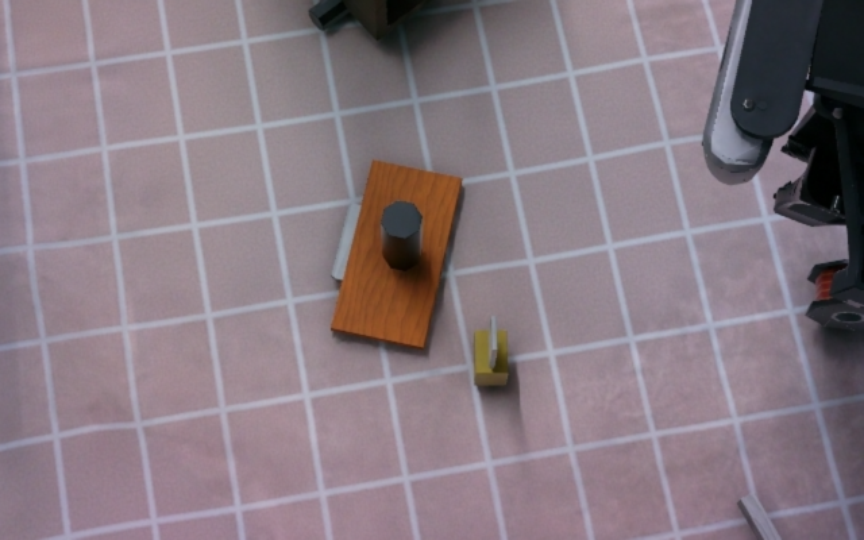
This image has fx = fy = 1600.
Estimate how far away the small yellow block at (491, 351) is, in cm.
72.7
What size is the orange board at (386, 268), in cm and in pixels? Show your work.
True span ~ 9.0 cm
Edges: (371, 338), (410, 167)
Span in the image = sqrt((410 - 371)**2 + (338 - 167)**2) = 175 px
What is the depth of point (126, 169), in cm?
79.3
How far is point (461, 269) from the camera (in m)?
0.777
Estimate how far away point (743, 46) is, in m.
0.562
